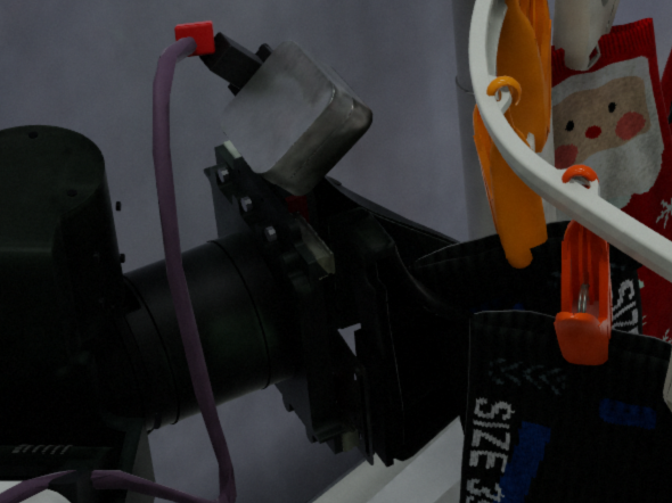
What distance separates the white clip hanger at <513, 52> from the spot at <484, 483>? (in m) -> 0.160 metres
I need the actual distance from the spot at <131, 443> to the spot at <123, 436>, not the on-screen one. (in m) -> Estimated: 0.008 metres.
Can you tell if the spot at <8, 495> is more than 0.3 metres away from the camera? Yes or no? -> Yes.
